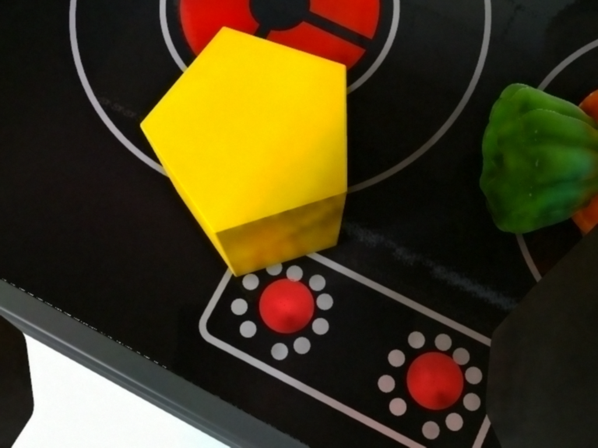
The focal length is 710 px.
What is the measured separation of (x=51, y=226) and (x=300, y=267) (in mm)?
59

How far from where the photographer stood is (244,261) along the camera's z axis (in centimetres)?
14.9

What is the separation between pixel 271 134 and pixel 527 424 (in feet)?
0.228

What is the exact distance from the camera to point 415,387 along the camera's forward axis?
0.155 metres

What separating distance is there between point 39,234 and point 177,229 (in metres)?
0.032

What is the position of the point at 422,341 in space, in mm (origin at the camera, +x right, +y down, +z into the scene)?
(28, 26, 157)

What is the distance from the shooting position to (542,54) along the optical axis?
0.176m

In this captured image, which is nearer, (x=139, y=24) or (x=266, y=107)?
(x=266, y=107)

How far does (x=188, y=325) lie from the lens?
0.521 ft

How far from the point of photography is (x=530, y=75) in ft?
0.572

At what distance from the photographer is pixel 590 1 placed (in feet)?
0.589

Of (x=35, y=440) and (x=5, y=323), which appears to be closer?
(x=5, y=323)

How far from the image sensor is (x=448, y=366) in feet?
0.512

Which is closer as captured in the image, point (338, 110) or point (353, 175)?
point (338, 110)

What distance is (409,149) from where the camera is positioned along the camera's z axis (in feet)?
0.556

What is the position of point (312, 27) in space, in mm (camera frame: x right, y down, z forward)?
(3, -50, 178)

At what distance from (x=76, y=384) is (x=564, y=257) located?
124 mm
